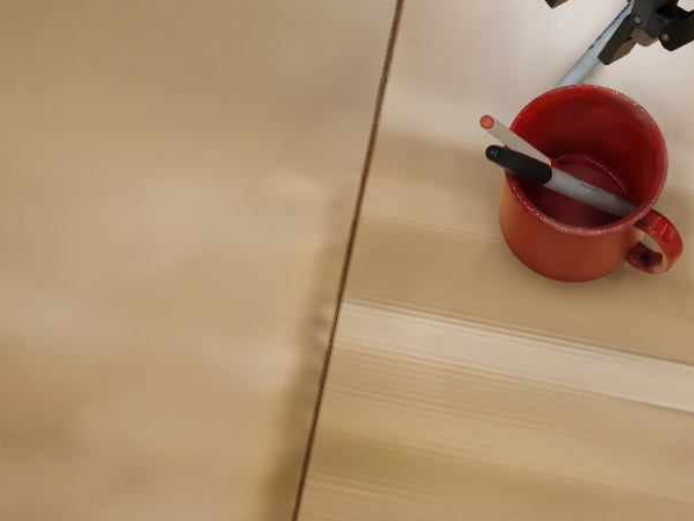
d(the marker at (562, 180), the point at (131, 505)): 0.29 m
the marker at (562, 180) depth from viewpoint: 2.42 m
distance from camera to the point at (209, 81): 2.50 m
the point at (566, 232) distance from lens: 2.39 m
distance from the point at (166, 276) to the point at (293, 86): 0.13 m
